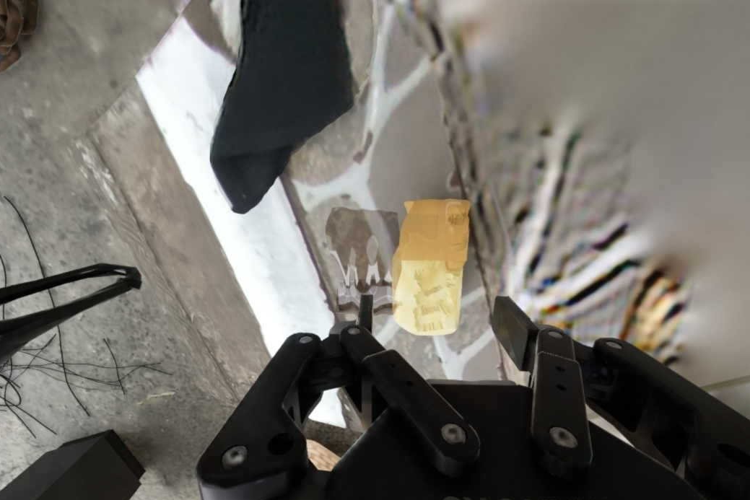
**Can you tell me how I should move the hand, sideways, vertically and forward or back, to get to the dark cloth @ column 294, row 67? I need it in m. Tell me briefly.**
Roughly 0.080 m to the left, 0.132 m up and 0.039 m forward.

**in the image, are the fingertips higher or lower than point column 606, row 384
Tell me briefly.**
In the image, the fingertips appear higher than point column 606, row 384.

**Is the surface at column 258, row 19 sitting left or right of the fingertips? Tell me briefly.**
left

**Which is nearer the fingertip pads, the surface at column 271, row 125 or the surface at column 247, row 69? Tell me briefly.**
The surface at column 271, row 125.

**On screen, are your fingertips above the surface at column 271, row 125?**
No.

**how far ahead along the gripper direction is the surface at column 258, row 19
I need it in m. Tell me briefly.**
It's 0.038 m.

